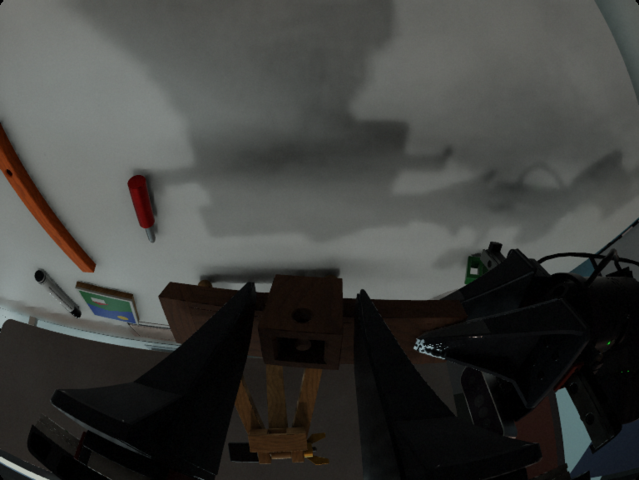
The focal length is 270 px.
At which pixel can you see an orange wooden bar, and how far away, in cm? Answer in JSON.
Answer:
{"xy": [78, 256], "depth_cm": 18.3}

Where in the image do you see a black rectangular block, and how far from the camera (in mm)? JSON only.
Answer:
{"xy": [241, 450], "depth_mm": 205}

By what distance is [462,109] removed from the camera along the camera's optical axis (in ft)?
0.417

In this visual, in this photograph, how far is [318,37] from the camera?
0.307 ft

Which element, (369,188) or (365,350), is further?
(369,188)

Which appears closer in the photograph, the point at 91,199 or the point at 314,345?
the point at 314,345

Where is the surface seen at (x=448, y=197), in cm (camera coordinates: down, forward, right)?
(-3.2, 19.2, 9.9)

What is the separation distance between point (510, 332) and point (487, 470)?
0.087m

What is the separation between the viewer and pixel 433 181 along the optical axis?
0.176m

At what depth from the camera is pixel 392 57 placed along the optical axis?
0.336ft

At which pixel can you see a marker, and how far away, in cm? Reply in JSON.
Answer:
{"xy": [64, 302], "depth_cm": 26.3}

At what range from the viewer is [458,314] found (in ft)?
0.371

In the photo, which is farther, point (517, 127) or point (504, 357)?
point (517, 127)

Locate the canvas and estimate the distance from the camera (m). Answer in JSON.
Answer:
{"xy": [107, 304], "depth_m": 0.276}

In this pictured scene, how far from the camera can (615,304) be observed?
0.312 feet

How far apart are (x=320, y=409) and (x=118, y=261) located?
0.497 m

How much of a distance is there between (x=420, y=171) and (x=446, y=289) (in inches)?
10.26

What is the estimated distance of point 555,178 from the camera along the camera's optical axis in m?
0.179

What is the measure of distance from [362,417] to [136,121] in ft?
0.546

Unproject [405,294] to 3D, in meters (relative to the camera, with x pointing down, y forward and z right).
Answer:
(0.075, 0.356, 0.118)

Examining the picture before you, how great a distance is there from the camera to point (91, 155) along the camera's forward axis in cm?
11.8
